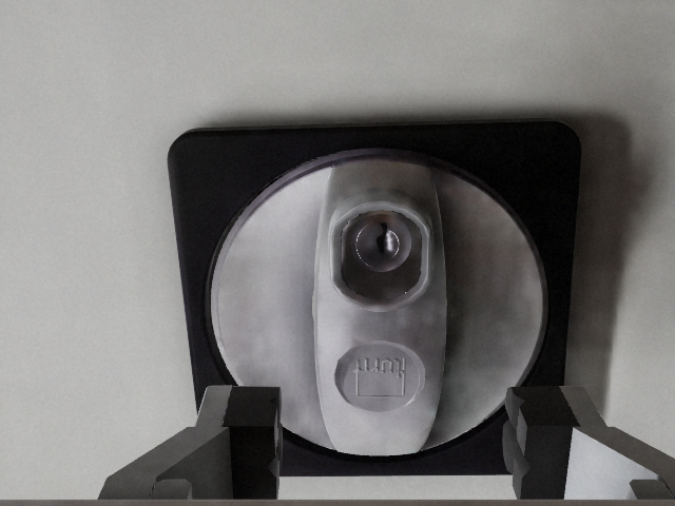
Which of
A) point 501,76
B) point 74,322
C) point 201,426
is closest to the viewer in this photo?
point 201,426

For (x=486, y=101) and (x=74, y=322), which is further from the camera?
(x=74, y=322)

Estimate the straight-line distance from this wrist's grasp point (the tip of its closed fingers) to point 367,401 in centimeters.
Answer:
1.1

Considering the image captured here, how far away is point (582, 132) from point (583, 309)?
1.62 inches

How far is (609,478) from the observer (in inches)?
5.31

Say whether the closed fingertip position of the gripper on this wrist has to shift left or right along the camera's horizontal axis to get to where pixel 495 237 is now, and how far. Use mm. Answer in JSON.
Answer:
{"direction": "right", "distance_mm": 23}

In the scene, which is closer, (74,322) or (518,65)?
(518,65)

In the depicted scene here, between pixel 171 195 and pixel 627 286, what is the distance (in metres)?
0.103

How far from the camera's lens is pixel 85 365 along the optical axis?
18.9 centimetres

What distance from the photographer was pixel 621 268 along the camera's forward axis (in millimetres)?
175

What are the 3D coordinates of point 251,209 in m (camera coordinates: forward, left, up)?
(0.169, 0.018, 0.009)

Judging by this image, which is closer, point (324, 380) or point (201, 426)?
point (201, 426)

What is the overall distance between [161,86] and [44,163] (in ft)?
0.105

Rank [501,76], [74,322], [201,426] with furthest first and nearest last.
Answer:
[74,322] → [501,76] → [201,426]

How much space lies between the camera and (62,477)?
0.201 metres

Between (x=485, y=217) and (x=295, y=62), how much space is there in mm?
51

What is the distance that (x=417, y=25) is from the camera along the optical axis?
6.22 inches

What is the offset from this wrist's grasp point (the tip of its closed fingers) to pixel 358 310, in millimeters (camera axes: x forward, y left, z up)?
(0, 7, 21)

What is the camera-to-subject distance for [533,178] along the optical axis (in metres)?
0.164

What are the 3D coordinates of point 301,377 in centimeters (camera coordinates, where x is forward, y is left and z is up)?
(18.6, 0.9, -3.0)

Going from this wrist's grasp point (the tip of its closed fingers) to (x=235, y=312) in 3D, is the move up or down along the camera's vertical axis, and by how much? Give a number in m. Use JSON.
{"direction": "up", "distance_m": 0.019}

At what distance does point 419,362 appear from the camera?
6.58 inches

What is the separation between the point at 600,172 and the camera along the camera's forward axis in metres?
0.167

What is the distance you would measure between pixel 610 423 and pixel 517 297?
0.141 feet

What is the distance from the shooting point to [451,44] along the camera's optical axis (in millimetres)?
159

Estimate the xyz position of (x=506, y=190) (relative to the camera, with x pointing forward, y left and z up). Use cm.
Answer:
(16.5, -3.6, 1.3)

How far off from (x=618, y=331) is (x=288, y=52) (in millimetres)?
97
